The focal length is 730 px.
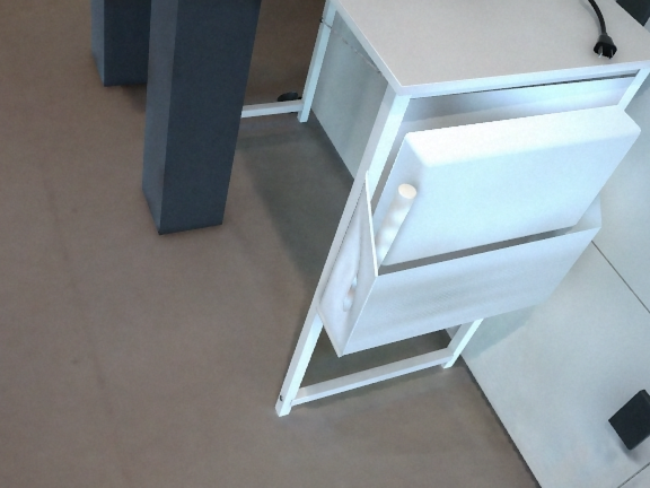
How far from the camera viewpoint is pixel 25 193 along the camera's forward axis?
1.52 m

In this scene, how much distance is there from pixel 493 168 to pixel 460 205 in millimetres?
61

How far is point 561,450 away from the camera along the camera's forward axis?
1.25m

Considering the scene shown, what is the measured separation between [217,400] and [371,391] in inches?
11.64

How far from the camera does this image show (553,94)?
2.955 feet

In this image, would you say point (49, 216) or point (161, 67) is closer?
point (161, 67)

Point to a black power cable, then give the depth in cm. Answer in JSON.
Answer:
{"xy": [607, 49], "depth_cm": 87.8}

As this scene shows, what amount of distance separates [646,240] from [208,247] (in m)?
0.86

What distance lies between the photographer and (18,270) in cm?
139.4

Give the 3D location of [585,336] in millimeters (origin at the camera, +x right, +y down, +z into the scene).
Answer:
(404, 143, 1159)

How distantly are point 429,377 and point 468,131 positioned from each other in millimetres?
711

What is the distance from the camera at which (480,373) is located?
1.43 meters

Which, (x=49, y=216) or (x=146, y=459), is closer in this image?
(x=146, y=459)

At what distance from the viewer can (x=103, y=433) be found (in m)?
1.22

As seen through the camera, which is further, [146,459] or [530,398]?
[530,398]

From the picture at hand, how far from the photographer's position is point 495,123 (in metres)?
0.88

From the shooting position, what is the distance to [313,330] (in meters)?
1.11

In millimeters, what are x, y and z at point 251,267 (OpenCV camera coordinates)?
(-155, 48, 1529)
